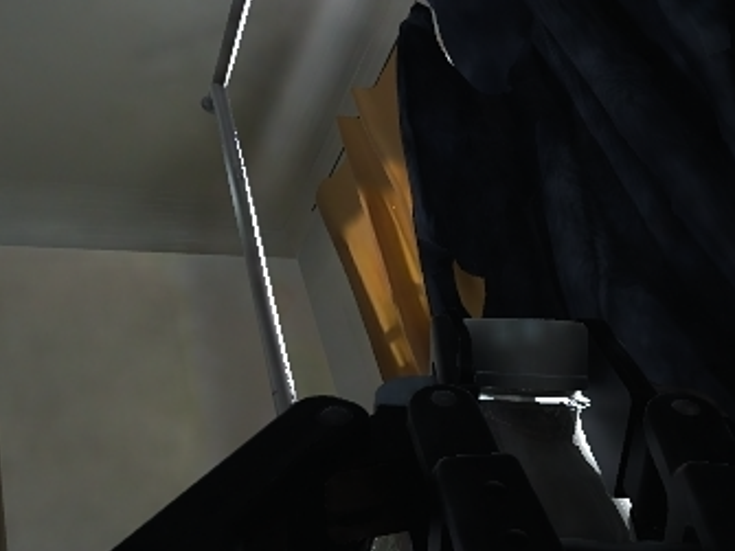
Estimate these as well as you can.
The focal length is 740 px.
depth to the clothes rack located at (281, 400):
31.1 inches
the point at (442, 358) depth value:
5.7 inches
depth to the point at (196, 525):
3.7 inches
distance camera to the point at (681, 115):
11.1 inches
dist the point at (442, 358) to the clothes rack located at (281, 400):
26.1 inches
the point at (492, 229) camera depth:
14.3 inches
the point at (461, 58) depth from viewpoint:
21.7 inches
